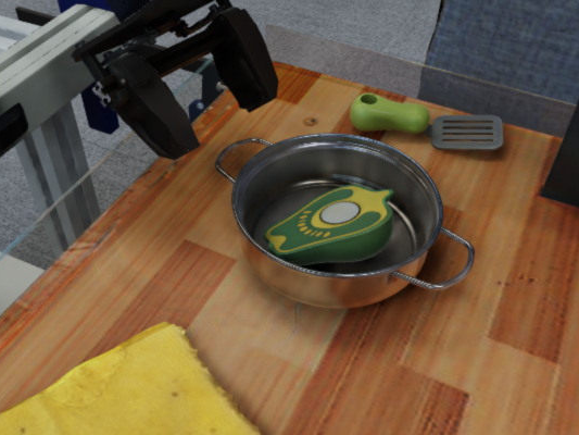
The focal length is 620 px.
[request] How far would I have to move to get from point x=139, y=323 to the spatula @ x=407, y=120 in a straight line?
A. 0.8 inches
B. 7.8 inches
C. 1.7 inches
D. 3.6 inches
[reply] B.
[request] Would the spatula @ x=407, y=120 be more than 20 inches from the camera in this shot?
A. No
B. Yes
[reply] A.
[request] What's farther from the viewpoint: point x=340, y=86 or point x=508, y=210?
A. point x=508, y=210
B. point x=340, y=86
[reply] B.
[request] camera to point x=397, y=361 distance pls
A. 6.9 inches
B. 10.6 inches
C. 4.4 inches
[reply] B.
[request] Say how far point x=397, y=361 is from point x=508, y=210.
A. 21.3 inches
B. 10.0 inches
C. 45.6 inches
D. 4.7 inches
[reply] D.
[request] How far off is point x=427, y=57 from whoever took this picture?
A. 16.8 inches
B. 8.9 inches
[reply] A.
